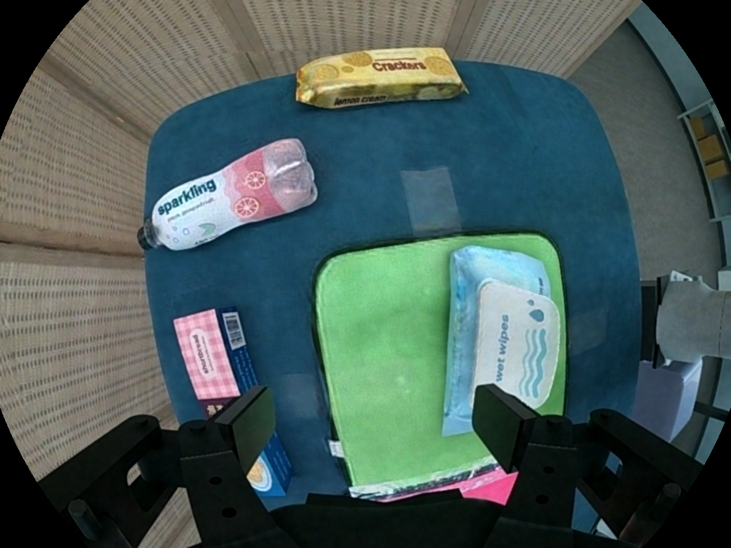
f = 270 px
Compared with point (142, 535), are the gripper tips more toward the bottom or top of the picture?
The gripper tips are nearer the top of the picture than point (142, 535).
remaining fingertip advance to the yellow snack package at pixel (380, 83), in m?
About 0.119 m along the axis.
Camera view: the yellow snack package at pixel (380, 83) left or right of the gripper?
Easy: right.
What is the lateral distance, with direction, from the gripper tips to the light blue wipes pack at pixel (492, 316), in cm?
10.9 cm right, approximately.
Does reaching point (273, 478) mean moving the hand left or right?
Hmm, left.
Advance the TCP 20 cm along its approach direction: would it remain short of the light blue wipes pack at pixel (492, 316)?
no
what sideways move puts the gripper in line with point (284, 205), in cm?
Best guess: 7.5 cm left.
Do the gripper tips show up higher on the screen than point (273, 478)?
Yes.
